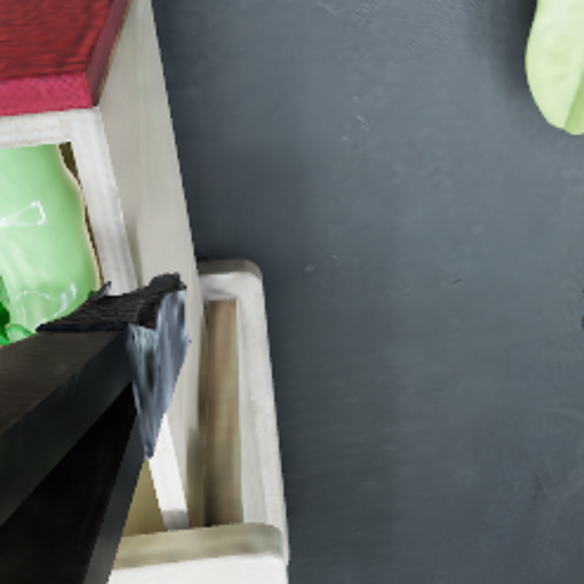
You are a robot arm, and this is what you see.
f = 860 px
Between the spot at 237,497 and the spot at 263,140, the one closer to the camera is the spot at 237,497.
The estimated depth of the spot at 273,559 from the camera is 18.4cm.
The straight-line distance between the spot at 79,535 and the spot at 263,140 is 15.2cm.
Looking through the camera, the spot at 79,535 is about 11.7cm away.
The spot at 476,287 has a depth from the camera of 28.4cm.
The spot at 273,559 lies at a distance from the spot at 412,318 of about 12.4cm.
